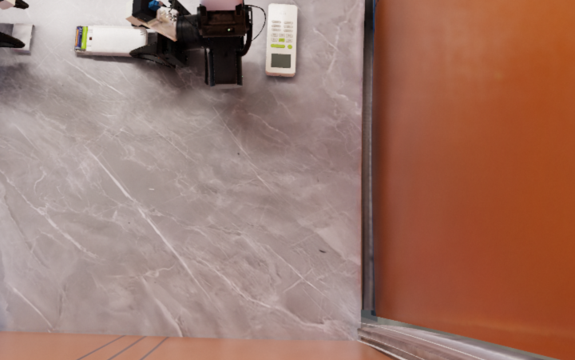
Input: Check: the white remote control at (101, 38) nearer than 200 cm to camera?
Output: Yes
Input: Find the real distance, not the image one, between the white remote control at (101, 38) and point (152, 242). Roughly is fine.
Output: 38 cm
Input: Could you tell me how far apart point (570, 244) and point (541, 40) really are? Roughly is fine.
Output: 16 cm
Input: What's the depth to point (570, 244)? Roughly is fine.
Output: 38 cm
